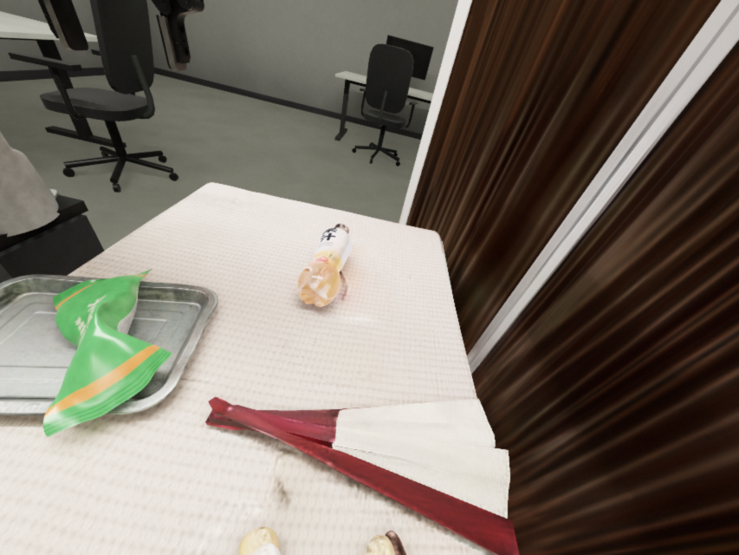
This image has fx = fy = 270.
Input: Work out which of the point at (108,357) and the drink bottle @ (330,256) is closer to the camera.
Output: the point at (108,357)
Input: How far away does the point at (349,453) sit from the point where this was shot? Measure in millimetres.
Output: 279 mm
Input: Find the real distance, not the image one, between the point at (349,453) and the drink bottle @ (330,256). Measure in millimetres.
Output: 285 mm
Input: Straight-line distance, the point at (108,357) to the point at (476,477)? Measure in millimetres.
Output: 386 mm
